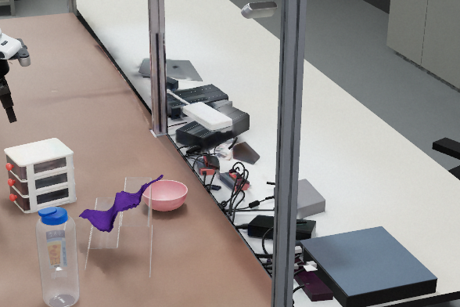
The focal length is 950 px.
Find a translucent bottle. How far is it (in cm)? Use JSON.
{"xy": [65, 274], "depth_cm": 224.9}
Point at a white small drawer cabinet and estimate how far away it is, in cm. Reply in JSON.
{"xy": [39, 161], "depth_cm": 268.7}
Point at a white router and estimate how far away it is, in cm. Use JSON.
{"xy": [210, 117], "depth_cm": 320.7}
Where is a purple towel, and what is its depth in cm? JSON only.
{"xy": [101, 224], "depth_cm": 247.0}
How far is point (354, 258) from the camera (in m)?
2.452
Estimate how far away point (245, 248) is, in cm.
256.0
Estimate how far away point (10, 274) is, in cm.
244.5
